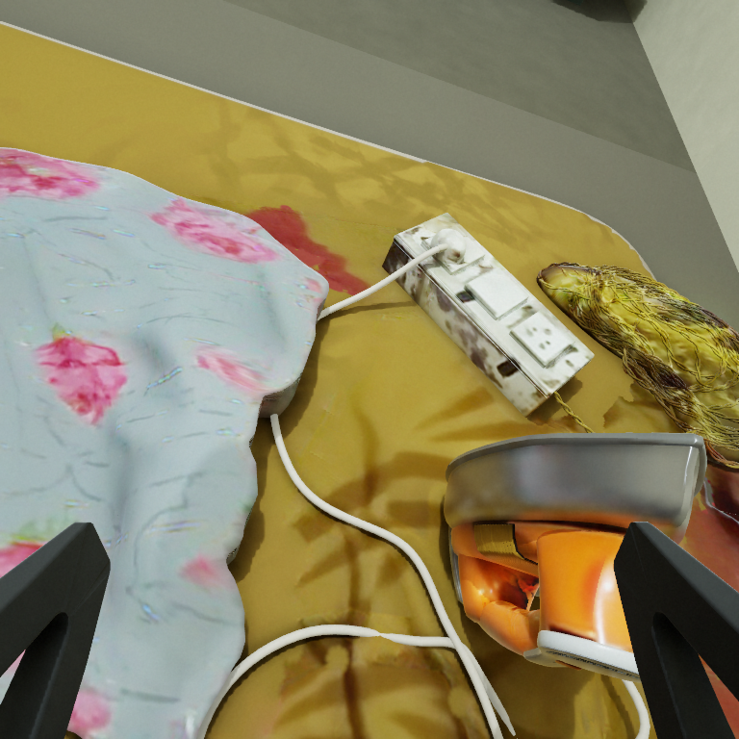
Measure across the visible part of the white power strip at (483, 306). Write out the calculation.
Physical size ≈ 21.6 cm
Edges: (409, 228), (560, 387)
Size in the image = sqrt((560 - 409)^2 + (387 - 228)^2) = 219 px
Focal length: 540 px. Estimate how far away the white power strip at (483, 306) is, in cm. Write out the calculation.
Depth = focal length * physical size / size in the image = 540 * 21.6 / 219 = 53.3 cm
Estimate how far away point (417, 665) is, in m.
0.370
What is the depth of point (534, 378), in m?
0.488
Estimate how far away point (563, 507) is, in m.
0.262
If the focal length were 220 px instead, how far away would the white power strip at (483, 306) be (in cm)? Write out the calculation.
Depth = focal length * physical size / size in the image = 220 * 21.6 / 219 = 21.7 cm
